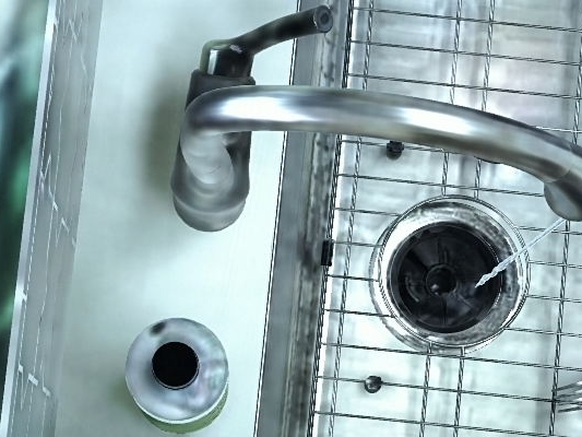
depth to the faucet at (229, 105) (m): 1.29
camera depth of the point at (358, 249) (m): 1.87
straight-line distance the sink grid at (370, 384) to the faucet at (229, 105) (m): 0.58
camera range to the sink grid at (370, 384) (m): 1.83
